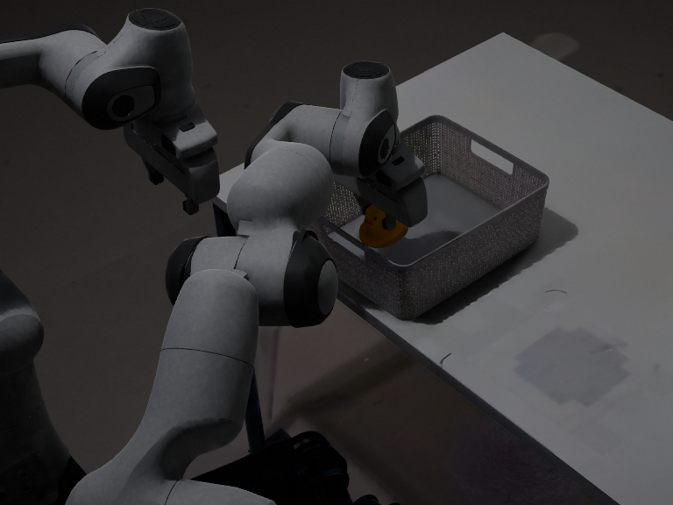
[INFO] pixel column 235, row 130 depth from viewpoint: 392 centimetres.
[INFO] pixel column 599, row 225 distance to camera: 233 centimetres.
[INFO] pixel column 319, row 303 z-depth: 163 centimetres.
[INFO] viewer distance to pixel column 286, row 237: 165 centimetres.
